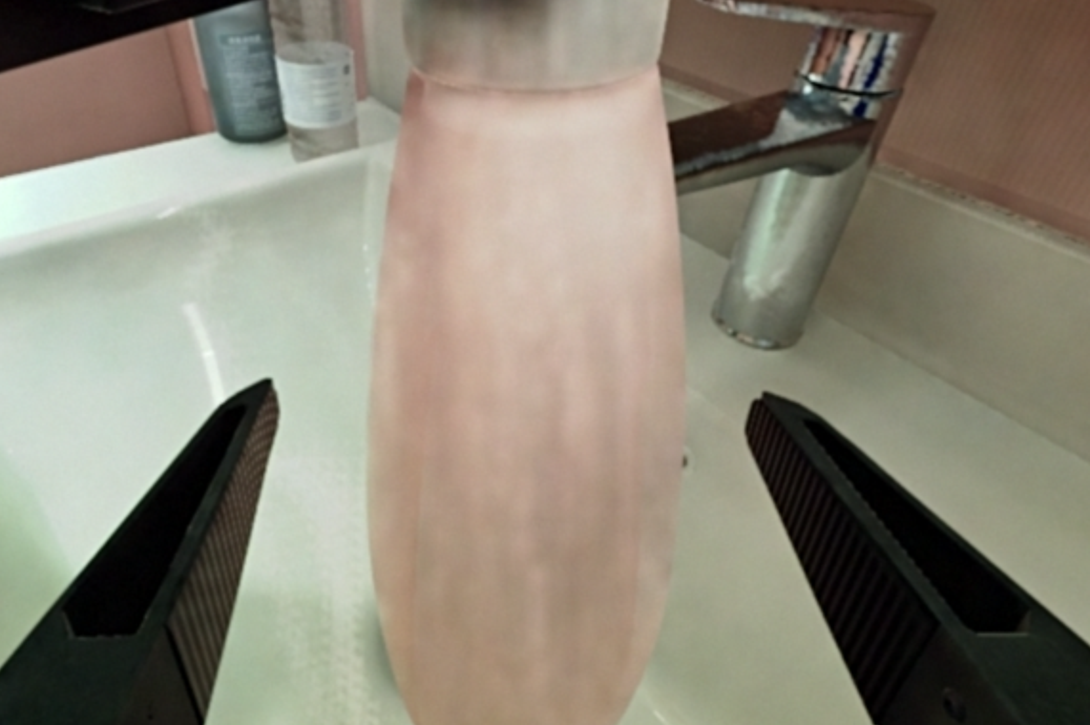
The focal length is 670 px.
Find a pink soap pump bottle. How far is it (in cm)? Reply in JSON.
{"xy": [565, 575], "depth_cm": 8.5}
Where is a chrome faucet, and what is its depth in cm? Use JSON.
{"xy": [793, 136], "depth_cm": 23.5}
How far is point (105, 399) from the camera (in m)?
0.387
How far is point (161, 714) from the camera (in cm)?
7.2
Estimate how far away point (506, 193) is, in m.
0.078
